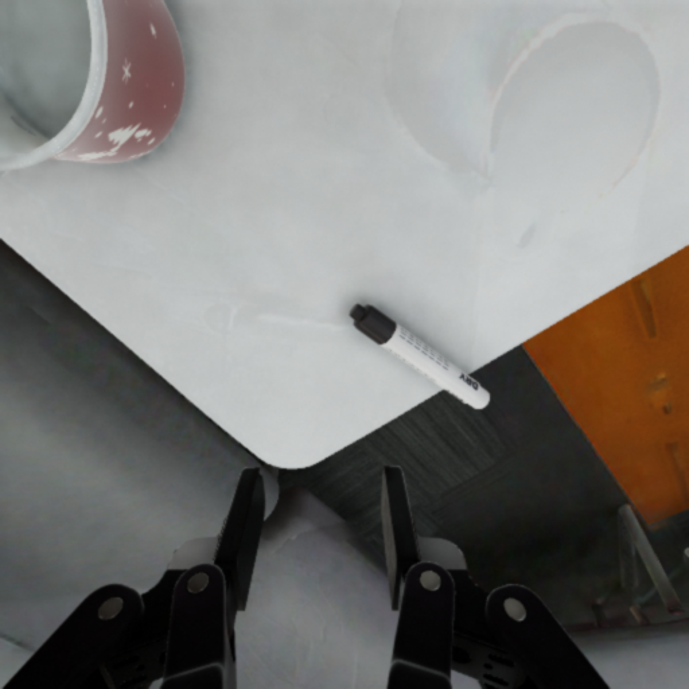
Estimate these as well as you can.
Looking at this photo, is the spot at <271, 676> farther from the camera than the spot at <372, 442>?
No
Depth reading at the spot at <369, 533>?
50.8 inches
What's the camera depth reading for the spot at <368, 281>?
9.7 inches
